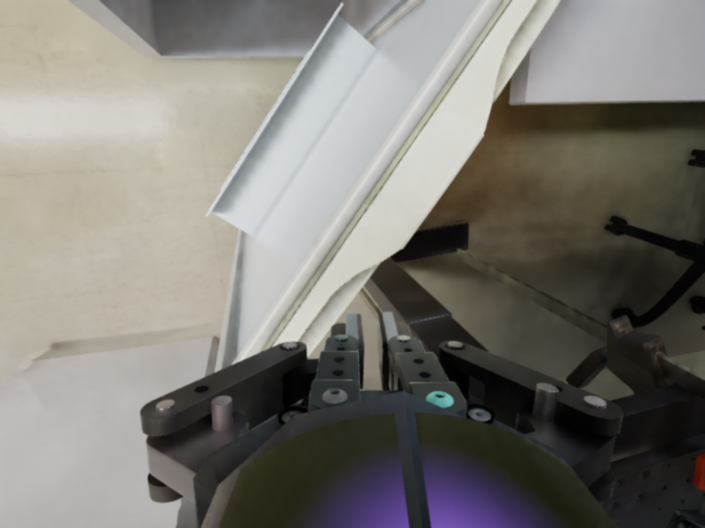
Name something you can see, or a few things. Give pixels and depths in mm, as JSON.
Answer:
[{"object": "black chair", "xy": [689, 276], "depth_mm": 1319}]

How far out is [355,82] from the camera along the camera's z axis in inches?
24.99

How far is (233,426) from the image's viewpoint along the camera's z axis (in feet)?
0.365

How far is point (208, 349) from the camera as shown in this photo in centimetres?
106.9

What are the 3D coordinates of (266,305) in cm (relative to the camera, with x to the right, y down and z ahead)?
(-7.7, 3.7, 35.8)

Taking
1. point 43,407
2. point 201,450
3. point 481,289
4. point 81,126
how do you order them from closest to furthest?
point 201,450, point 43,407, point 81,126, point 481,289

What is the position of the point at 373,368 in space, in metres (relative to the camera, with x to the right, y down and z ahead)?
(0.068, 0.344, 1.308)

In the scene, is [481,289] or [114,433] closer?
[114,433]

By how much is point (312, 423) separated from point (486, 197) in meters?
1.248

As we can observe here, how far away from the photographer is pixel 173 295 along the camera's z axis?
1086mm

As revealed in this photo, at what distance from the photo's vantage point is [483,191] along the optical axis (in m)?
1.207

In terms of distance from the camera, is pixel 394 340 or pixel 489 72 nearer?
pixel 394 340

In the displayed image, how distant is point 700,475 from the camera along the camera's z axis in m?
0.340

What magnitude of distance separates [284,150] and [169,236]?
0.553 m

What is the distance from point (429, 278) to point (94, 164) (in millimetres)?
951

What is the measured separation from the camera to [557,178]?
1.253 m

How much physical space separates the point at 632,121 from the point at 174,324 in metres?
1.509

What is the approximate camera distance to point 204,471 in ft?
0.286
